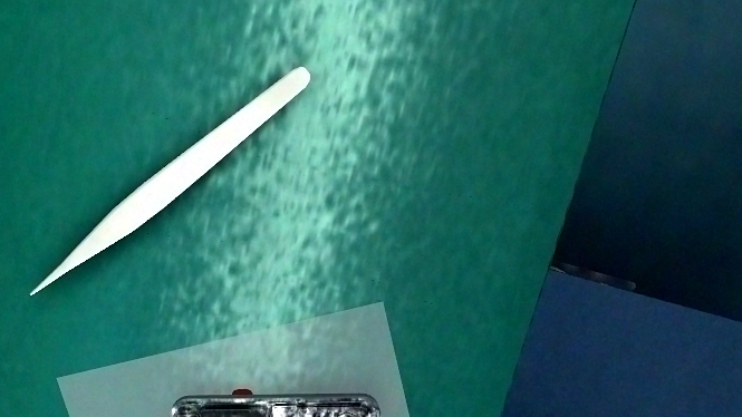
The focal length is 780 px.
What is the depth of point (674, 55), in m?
0.965
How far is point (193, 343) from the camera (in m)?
0.281
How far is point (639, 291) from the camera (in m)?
1.033
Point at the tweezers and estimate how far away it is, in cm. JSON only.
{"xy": [212, 152], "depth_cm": 26.1}
